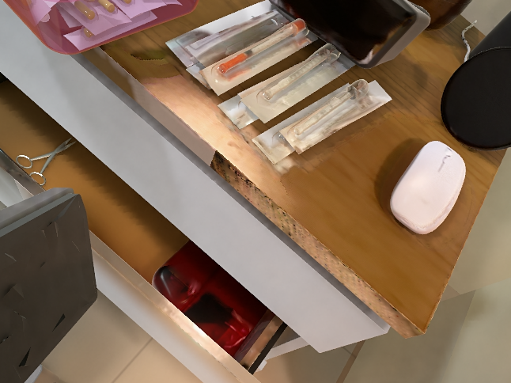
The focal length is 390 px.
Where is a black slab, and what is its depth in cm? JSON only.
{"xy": [356, 8], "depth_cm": 35.3}
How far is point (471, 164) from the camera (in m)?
0.426
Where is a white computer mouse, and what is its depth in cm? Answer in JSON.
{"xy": [436, 161], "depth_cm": 36.1}
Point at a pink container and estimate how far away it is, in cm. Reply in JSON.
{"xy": [59, 13], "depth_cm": 26.6}
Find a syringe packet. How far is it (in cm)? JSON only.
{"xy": [334, 111], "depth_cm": 35.6}
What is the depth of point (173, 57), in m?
0.346
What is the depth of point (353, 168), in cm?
36.3
